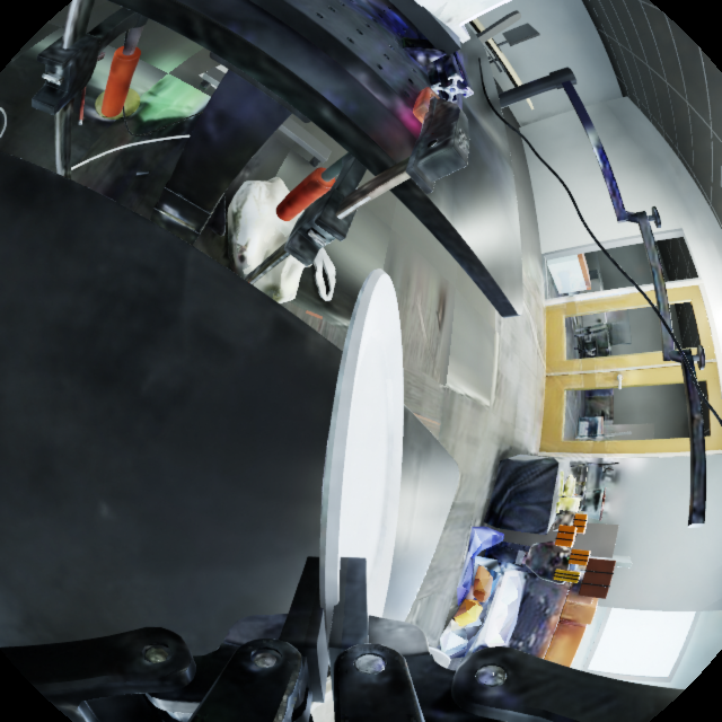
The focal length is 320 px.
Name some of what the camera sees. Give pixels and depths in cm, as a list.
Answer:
- white plate (348, 516): 10.8 cm

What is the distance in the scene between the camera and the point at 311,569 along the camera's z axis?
2.72 inches

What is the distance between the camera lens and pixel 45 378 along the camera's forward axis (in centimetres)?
9.3

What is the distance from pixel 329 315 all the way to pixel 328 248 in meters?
0.26

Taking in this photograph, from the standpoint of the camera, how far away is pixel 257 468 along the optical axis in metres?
0.17

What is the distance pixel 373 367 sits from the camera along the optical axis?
6.28 inches

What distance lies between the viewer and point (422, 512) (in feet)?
0.89

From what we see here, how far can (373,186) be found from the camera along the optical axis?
15.6 centimetres

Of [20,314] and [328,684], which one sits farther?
[328,684]

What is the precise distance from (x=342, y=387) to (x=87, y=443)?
13.3 centimetres

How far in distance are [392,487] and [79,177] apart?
3.443ft

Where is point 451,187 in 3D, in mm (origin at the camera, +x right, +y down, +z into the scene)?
(65, -123, 197)

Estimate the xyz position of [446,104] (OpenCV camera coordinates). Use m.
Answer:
(0.052, -0.156, 0.145)

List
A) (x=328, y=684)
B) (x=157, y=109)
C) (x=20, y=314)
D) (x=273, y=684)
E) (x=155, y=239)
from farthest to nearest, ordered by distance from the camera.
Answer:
(x=157, y=109), (x=328, y=684), (x=155, y=239), (x=20, y=314), (x=273, y=684)

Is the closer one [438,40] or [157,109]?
[438,40]

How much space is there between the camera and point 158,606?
0.11m

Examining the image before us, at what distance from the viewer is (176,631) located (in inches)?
4.46
